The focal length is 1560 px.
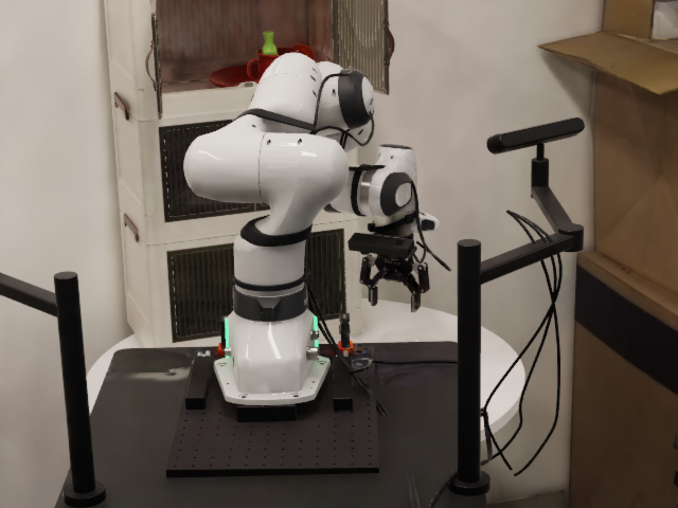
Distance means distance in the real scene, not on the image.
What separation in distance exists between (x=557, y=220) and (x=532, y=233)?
1.580 meters

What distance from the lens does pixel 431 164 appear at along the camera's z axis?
3.732 meters

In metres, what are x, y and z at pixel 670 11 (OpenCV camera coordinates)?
(0.759, -0.557, 3.585)

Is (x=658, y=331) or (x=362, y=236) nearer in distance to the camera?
(x=362, y=236)

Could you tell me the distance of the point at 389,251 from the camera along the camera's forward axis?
307.7 centimetres

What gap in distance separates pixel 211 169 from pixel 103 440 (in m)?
0.444

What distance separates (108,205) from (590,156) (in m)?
1.198

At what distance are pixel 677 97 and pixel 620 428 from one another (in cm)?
84.2

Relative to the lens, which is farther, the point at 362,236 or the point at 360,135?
the point at 362,236

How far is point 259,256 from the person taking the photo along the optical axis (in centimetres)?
241.7

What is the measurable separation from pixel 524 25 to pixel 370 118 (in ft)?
3.747

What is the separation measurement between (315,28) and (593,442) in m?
1.290

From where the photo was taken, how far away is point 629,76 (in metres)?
3.366

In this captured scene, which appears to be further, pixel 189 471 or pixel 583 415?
pixel 583 415

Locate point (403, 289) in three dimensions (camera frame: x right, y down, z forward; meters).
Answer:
(0.156, 0.086, 3.808)

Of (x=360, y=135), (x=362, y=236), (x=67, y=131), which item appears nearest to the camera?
(x=360, y=135)

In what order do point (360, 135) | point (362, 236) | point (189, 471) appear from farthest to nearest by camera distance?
point (362, 236) > point (360, 135) > point (189, 471)

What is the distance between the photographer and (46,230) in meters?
3.481

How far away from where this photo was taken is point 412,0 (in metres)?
3.593

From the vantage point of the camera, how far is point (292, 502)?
2.170m

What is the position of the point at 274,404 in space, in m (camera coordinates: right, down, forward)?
(-0.098, 0.231, 2.389)

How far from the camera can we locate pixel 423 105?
12.071 ft

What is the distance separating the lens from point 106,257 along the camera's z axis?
139.55 inches
